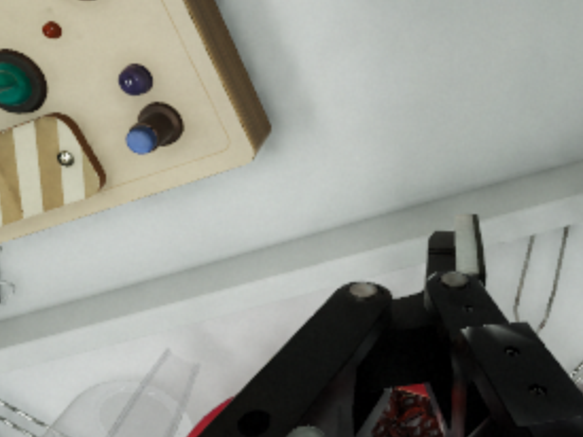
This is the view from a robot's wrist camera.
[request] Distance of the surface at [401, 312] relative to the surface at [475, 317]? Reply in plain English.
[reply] My estimate is 17 mm.
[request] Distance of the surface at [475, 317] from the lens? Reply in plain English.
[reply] Approximately 106 mm.
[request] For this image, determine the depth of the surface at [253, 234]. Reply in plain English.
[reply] 266 mm.
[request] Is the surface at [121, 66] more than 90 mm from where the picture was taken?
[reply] yes
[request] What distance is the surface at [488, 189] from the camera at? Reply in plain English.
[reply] The camera is 229 mm from the surface at [488, 189].
